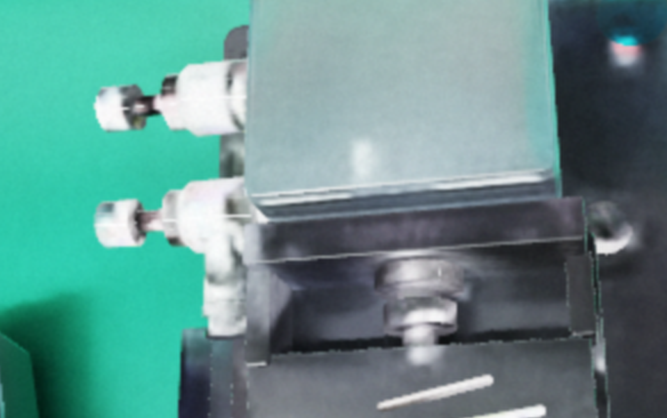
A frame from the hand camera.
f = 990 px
**I'm trying to figure out if point <531, 42> or point <147, 165> is closer to the camera. Which?**
point <531, 42>

**From the camera's point of view, is point <151, 101> or the stray pin at <410, 398> farther away?**
point <151, 101>

**For this image, determine the depth of point <649, 39>. Use millimetres.**
299mm

**Camera distance of point <544, 49>, in millimetres?**
203mm

**Tell me how far it is between the stray pin at <410, 398> and point <151, 101>. Use millimetres.**
105mm

**i need the depth for point <576, 387>
Use millimetres.**
200mm

**How far is point <560, 243> from where the picture was taken, in millimetres?**
206mm

**What's the distance between point <531, 42> and point <147, 165>, in millimetres?**
221mm

